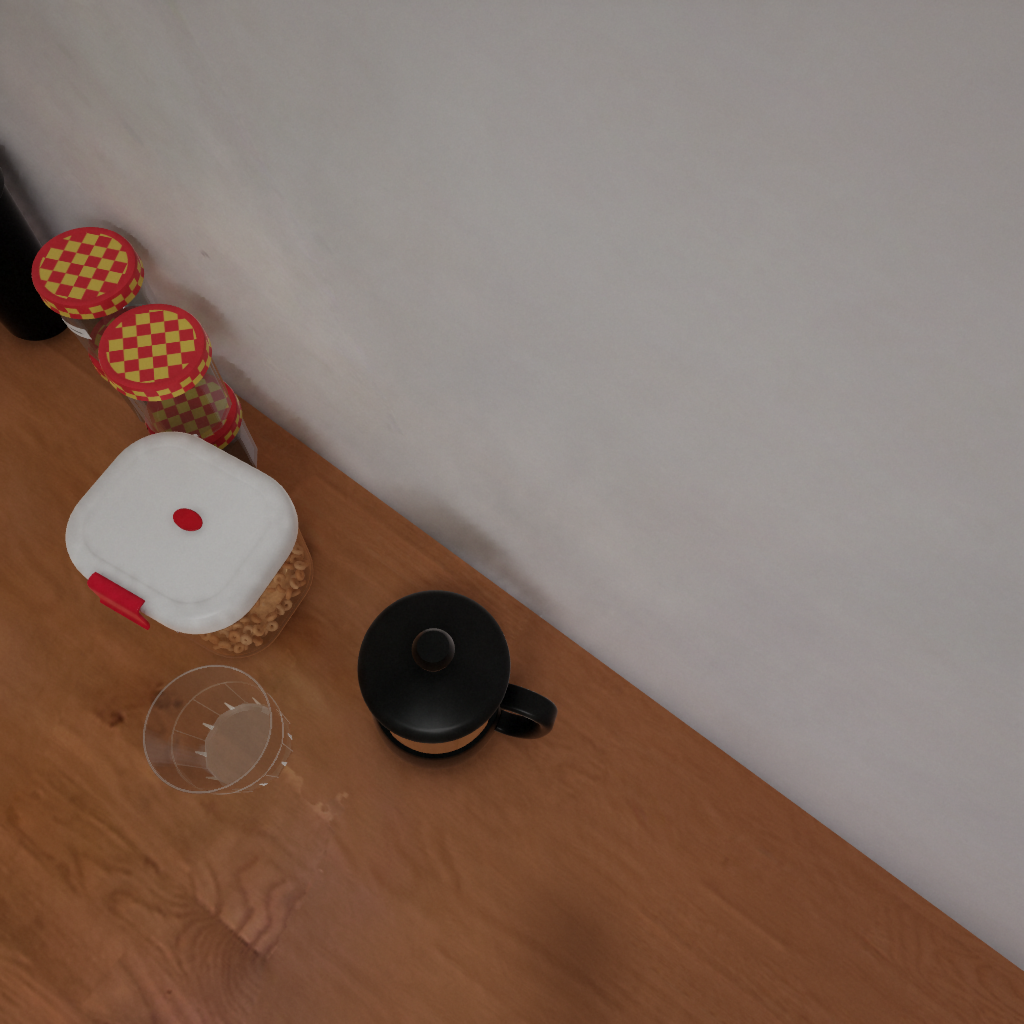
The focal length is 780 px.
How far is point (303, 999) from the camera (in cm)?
59.5
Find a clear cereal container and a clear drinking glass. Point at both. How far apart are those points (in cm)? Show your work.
Clear cereal container: at (202, 539), depth ≈ 57.9 cm
Clear drinking glass: at (223, 729), depth ≈ 65.4 cm
Difference in the image plane ≈ 16.2 cm
Depth difference = 65.4 - 57.9 = 7.5 cm
Total distance = √(difference in the image plane² + depth difference²) = √(16.2² + 7.5²) = 17.9 cm
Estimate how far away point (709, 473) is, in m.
0.371
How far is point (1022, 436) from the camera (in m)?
0.246
